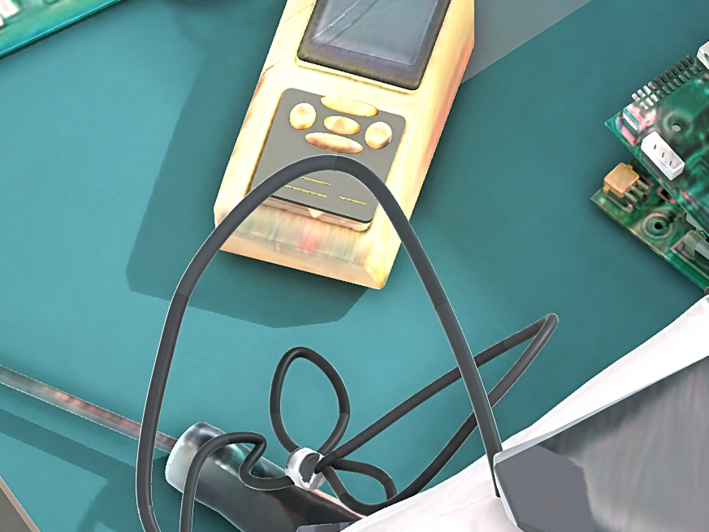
How much distance separates the camera from point (x=524, y=434)? Measure in centimetres. 93.1 cm
How much distance separates the camera from the black power cord located at (x=312, y=470)? Measure in centimetres. 100.7 cm
How much distance separates the camera from point (x=118, y=165)? Measure in centimetres. 116.4 cm
How much distance separates the camera from point (x=434, y=222)? Measure in centimetres. 115.1 cm
How much distance separates the camera from point (x=87, y=222)? Measure in centimetres. 115.2 cm
How much distance separates the camera from point (x=56, y=0)? Measure in centimetres. 119.5 cm
